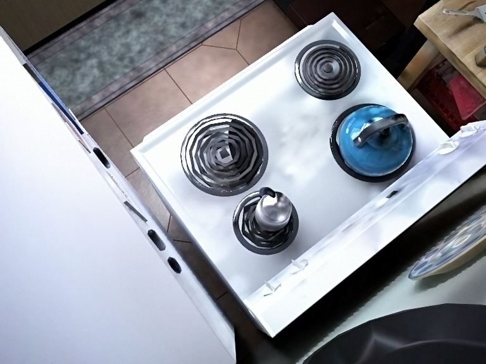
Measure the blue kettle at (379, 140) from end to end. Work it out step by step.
Real size ≈ 19.7 cm
Edges: (339, 140), (412, 140)
Size in pixels = 412 - 339 = 73 px
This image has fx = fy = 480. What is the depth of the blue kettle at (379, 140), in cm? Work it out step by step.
Distance from the camera = focal length · real size / size in pixels = 480 · 19.7 / 73 = 129.5 cm
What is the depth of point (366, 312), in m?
1.02
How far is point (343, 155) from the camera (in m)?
1.33
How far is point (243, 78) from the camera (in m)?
1.44
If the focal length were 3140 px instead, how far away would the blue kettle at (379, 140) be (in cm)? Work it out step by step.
Distance from the camera = focal length · real size / size in pixels = 3140 · 19.7 / 73 = 847.4 cm
